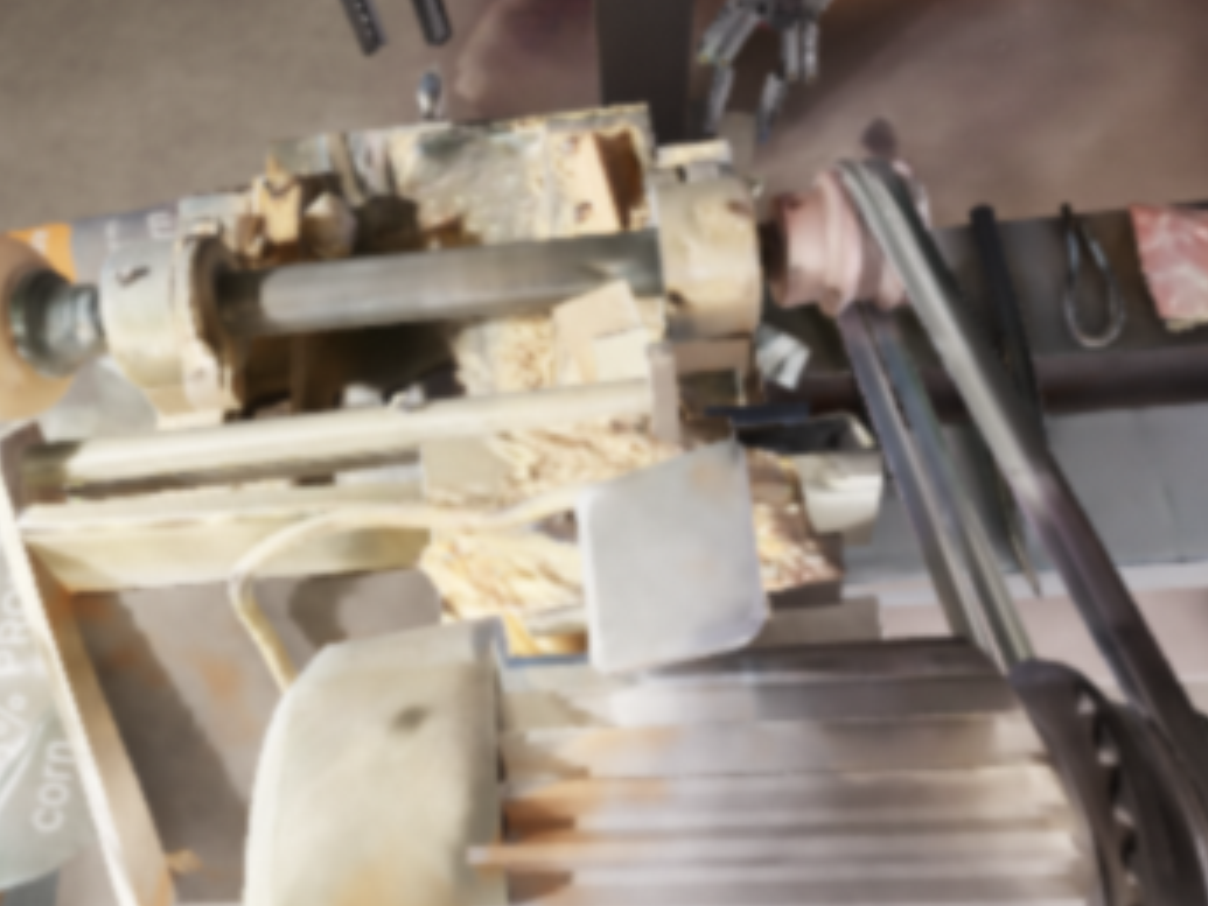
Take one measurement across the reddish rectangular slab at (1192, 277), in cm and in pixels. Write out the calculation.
Real span ≈ 12.2 cm
Opposite edges: (1169, 207), (1207, 321)
Span in the image = √((1207 − 1169)² + (321 − 207)²) = 120 px
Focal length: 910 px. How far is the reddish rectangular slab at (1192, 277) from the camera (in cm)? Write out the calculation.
Depth = focal length × real span ÷ span in the image = 910 × 12.2 ÷ 120 = 92.5 cm
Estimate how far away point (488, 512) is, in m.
0.381
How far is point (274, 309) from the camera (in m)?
0.595
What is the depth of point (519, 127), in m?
0.730
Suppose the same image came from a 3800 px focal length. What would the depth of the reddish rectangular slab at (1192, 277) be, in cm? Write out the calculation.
Depth = focal length × real span ÷ span in the image = 3800 × 12.2 ÷ 120 = 386.3 cm
